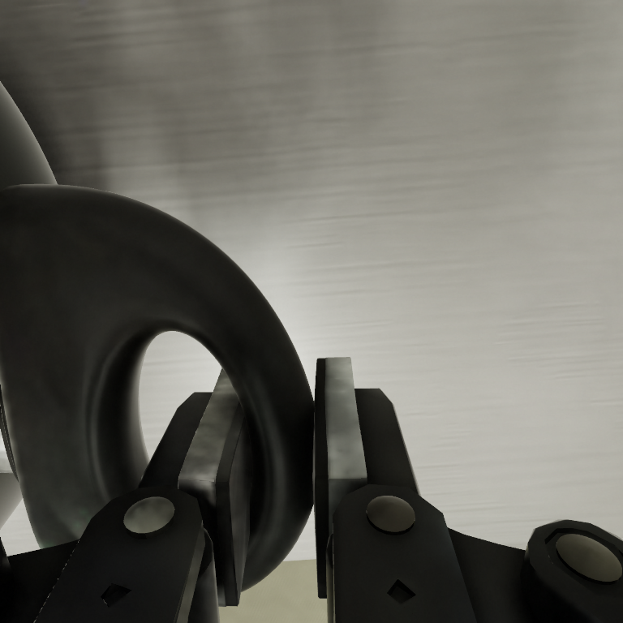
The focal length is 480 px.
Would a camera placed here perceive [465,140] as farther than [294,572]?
No

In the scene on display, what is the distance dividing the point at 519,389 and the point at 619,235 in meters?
0.070

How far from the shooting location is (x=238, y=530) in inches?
2.71

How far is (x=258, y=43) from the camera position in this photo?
0.501 feet

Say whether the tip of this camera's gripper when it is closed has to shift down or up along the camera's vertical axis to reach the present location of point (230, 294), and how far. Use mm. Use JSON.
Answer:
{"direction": "up", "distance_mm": 19}

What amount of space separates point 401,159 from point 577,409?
0.129 m

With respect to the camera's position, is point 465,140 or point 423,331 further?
point 423,331

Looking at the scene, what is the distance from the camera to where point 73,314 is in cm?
7.1

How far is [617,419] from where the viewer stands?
0.206 meters

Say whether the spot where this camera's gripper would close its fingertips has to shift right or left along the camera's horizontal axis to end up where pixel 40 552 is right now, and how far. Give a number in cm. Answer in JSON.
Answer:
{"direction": "left", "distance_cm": 2.6}

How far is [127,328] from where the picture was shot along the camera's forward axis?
69 millimetres

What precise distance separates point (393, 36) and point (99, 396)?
0.140 m

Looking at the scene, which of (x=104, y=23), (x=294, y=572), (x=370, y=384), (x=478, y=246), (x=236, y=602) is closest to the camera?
(x=236, y=602)

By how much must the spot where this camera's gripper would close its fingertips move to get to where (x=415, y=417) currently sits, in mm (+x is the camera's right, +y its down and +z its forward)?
(49, 28, 106)

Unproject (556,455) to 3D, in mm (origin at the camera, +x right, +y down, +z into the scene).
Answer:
(108, 63, 212)

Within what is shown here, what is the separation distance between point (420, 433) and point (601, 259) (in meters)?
0.098

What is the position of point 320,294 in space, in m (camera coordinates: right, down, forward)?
(0.003, -0.006, 0.184)

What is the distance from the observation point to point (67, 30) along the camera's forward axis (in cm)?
15.1

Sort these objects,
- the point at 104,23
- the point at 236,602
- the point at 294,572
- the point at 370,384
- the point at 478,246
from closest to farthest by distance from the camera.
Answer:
the point at 236,602 < the point at 104,23 < the point at 478,246 < the point at 370,384 < the point at 294,572

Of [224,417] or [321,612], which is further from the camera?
[321,612]

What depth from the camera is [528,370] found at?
19.7 cm

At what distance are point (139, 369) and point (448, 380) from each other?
146 millimetres

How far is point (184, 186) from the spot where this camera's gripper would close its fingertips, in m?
0.101

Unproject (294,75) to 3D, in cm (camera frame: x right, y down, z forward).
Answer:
(-0.5, -7.6, 15.6)

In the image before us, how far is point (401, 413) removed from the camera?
20.3 cm

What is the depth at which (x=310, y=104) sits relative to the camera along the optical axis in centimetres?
15.9
